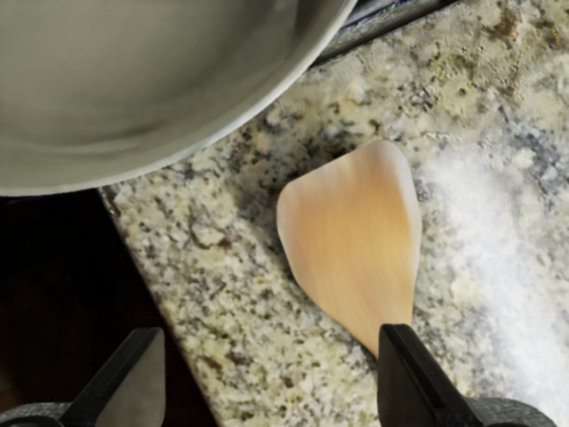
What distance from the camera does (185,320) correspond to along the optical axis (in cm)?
29.5

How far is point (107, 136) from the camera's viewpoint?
211mm

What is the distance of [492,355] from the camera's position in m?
0.314

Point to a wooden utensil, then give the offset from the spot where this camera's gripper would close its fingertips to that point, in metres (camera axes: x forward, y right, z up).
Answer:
(348, 263), offset (0.183, 0.043, 0.004)

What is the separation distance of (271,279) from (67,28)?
0.178 metres

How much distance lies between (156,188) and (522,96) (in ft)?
0.791

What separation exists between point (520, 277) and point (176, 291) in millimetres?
227

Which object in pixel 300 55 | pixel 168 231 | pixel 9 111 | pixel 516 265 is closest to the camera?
pixel 300 55

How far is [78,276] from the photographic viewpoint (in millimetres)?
1024

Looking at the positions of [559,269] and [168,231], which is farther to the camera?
[559,269]

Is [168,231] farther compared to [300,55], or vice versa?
[168,231]

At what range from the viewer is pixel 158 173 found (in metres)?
0.286

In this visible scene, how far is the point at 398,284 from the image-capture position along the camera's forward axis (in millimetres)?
293

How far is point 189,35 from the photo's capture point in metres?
0.214

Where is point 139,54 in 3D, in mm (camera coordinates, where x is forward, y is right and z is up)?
(212, -66, 72)

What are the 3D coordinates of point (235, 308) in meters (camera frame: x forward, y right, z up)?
(0.297, -0.031, -0.060)

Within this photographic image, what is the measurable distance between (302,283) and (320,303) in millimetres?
19

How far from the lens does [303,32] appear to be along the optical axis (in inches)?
8.04
